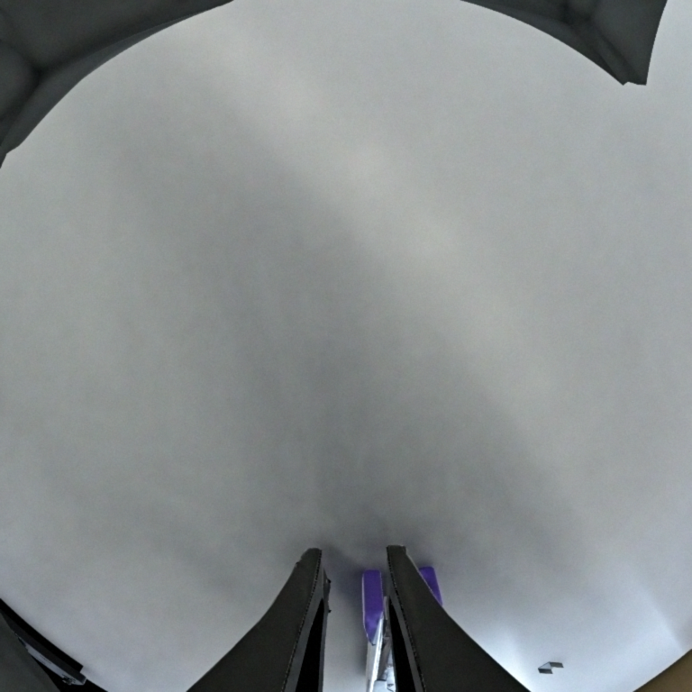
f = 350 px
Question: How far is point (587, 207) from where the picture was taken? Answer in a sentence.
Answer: Point (587, 207) sits 0.067 m from the camera.

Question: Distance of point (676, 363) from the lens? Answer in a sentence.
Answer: The distance from the camera to point (676, 363) comes out to 0.077 m.

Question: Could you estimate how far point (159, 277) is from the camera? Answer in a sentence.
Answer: Looking through the camera, point (159, 277) is about 0.073 m away.

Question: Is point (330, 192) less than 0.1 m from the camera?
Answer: yes

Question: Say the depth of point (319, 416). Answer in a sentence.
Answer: Along the camera's viewing axis, point (319, 416) is 0.081 m out.

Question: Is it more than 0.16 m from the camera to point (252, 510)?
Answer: no

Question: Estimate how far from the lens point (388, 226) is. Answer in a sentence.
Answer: The photo places point (388, 226) at a depth of 0.070 m.

